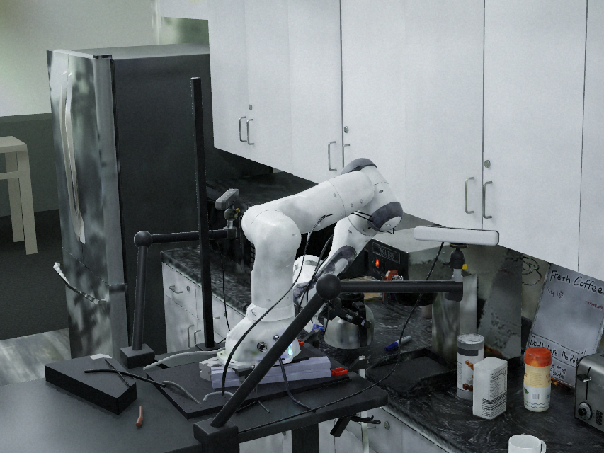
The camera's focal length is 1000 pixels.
Q1. Find the distance between the creamer bottle at (x=534, y=385) and the camera. Answer in feet. Digits only.
A1. 9.2

Q2. Given the spot at pixel (x=374, y=18) and the spot at pixel (x=309, y=368), return the one closer to the camera.
A2. spot at pixel (x=309, y=368)

Q3. Let me know whether the cabinet door at (x=542, y=43) is farther from the camera than 3.6 ft. Return a boolean.
A3. true

Q4. Report the depth value at the spot at pixel (x=549, y=180). Answer in feet. Digits only.
A4. 8.6

Q5. So how far away from us is the spot at pixel (x=453, y=51) in this picture in feet? Digits only.
A5. 9.5

